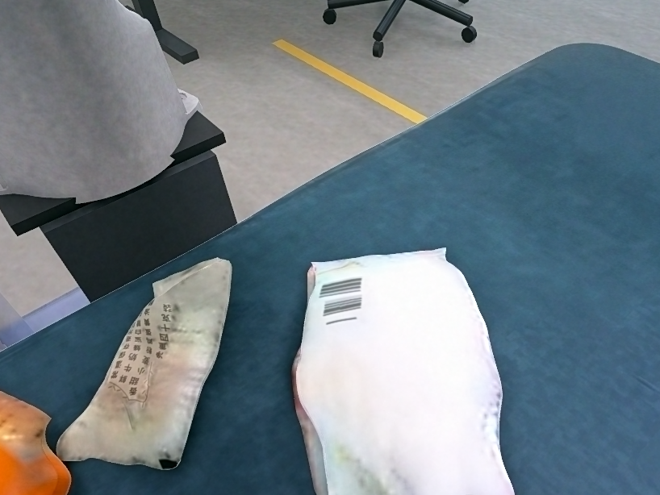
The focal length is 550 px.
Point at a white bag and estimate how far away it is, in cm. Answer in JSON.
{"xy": [436, 463], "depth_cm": 25.4}
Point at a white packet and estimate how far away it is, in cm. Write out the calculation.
Pixel: (174, 370)
Edge pixels: (115, 462), (181, 271)
Apparent size = √((181 - 115)² + (462 - 271)²) = 202 px
True size ≈ 11.3 cm
Distance = focal length · true size / apparent size = 550 · 11.3 / 202 = 30.8 cm
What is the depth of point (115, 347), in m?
0.325
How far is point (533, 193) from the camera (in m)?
0.401
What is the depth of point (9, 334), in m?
0.515
